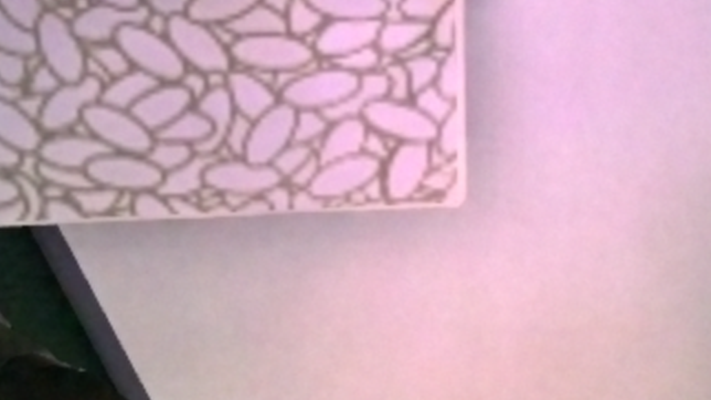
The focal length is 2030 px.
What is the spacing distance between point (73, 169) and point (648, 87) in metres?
0.046

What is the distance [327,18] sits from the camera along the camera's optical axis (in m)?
0.121

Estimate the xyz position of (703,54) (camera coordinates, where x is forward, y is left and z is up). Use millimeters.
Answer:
(147, -25, 11)

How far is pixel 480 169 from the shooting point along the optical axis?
0.152 m

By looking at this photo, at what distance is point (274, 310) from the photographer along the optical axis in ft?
0.520

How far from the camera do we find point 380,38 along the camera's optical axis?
121 mm

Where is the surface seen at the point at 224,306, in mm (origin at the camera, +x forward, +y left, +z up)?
(158, 10, -8)

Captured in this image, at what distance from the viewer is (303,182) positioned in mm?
126

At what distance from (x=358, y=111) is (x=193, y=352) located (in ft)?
0.140

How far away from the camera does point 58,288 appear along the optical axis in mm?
166

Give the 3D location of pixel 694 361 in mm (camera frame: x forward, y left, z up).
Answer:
(161, -27, -13)

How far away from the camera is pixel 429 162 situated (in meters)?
0.125

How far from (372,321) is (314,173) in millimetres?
35

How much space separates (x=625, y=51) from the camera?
5.80 inches

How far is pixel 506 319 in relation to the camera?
0.521ft
